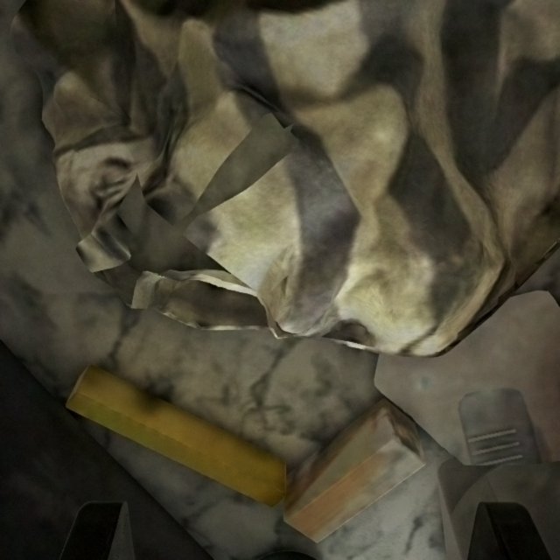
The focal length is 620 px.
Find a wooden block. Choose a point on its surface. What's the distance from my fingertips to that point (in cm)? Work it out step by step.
Where the fingertips would meet: at (300, 521), depth ≈ 10.4 cm
Wooden block: at (388, 444), depth ≈ 29.2 cm
Forward = object depth - fingertip depth = 29.2 - 10.4 = 18.8 cm
Right of the fingertips ≈ 4.7 cm
Down from the fingertips ≈ 3.7 cm
Distance = sqrt(forward^2 + right^2 + down^2) = sqrt(18.8^2 + 4.7^2 + 3.7^2) = 19.7 cm
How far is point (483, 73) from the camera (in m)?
0.214
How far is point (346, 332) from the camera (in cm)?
26.7
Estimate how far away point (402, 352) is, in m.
0.260
